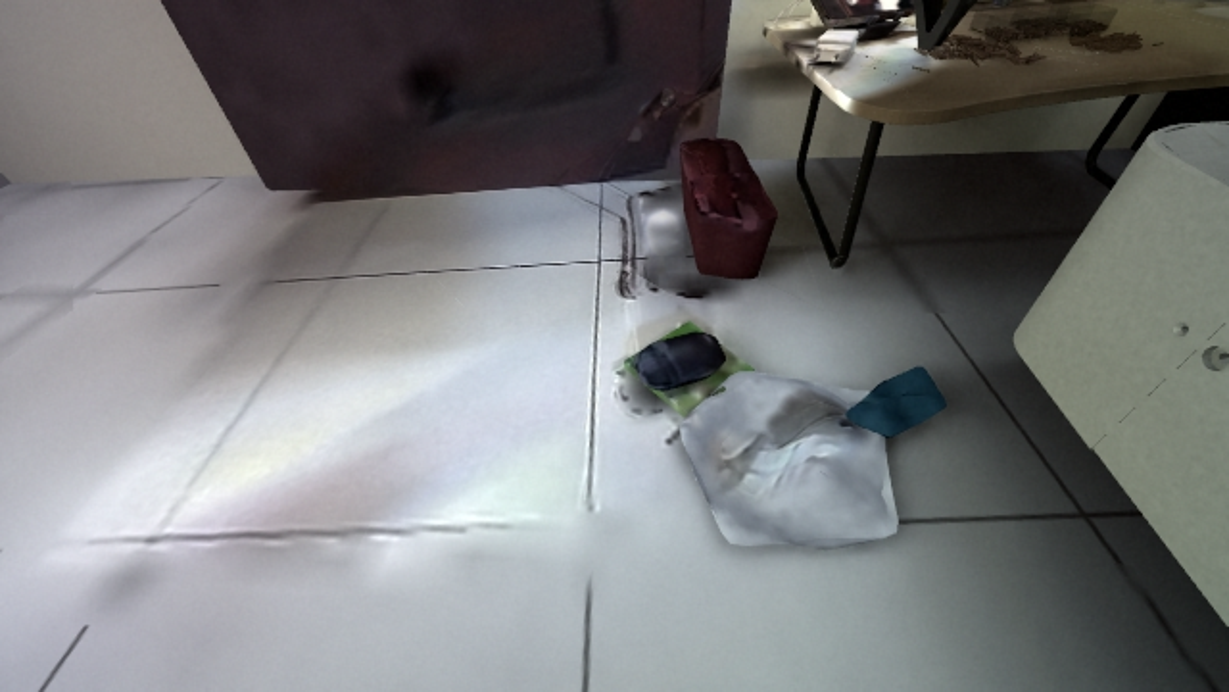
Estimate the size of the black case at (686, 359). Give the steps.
Actual size ≈ 9.7 cm
Edge pixels: (635, 372), (723, 350)
Size in pixels = √((723 − 635)² + (372 − 350)²) = 91 px
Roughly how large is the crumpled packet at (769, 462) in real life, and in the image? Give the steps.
Actual size ≈ 17.0 cm
Edge pixels: (695, 475), (884, 443)
Size in pixels = √((884 − 695)² + (475 − 443)²) = 192 px
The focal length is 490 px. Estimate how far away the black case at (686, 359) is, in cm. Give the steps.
Depth = focal length × actual size ÷ size in pixels = 490 × 9.7 ÷ 91 = 52.2 cm
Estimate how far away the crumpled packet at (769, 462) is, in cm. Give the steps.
Depth = focal length × actual size ÷ size in pixels = 490 × 17.0 ÷ 192 = 43.4 cm
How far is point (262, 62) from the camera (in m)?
0.788
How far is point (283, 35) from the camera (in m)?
0.757
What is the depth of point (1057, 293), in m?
0.406
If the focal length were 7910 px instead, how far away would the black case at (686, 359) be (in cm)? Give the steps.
Depth = focal length × actual size ÷ size in pixels = 7910 × 9.7 ÷ 91 = 843.2 cm
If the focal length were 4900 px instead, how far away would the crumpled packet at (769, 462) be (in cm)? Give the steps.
Depth = focal length × actual size ÷ size in pixels = 4900 × 17.0 ÷ 192 = 433.9 cm
